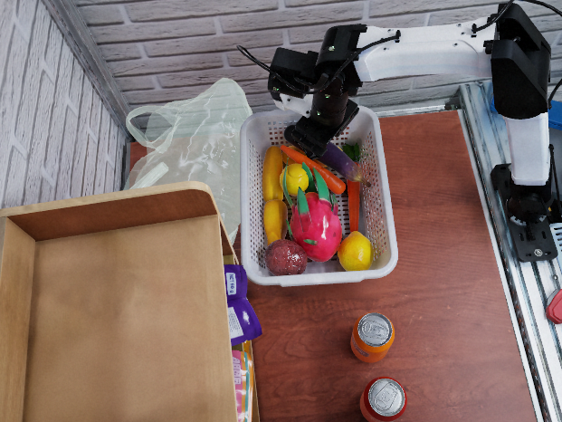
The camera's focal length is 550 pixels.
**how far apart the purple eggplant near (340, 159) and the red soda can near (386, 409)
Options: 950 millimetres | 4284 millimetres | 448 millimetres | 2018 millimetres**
448 millimetres

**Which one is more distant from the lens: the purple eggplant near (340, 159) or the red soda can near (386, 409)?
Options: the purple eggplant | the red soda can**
the purple eggplant

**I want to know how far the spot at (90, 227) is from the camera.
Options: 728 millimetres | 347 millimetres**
728 millimetres

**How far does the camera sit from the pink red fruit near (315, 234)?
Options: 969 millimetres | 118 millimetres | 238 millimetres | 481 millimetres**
969 millimetres

